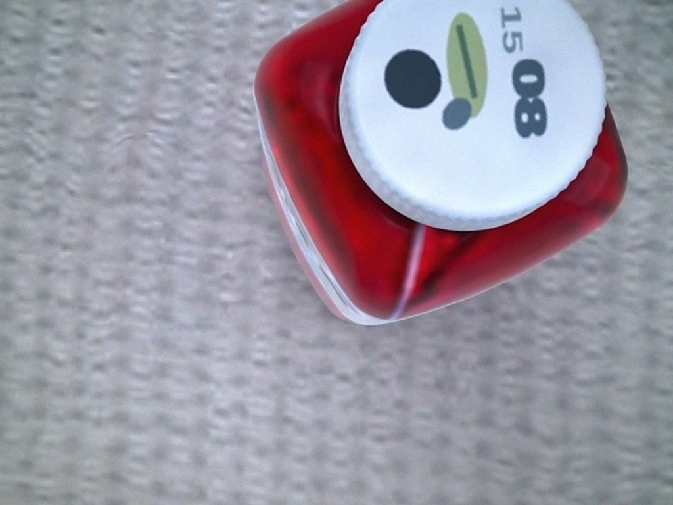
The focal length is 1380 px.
**Question:** Give me the depth of pixel <98, 289>. In cm, please.
**Answer:** 39.0

**Question:** Give me the depth of pixel <407, 31>. In cm, please.
**Answer:** 20.8

**Question:** Give me the depth of pixel <650, 11>. In cm, please.
**Answer:** 40.2

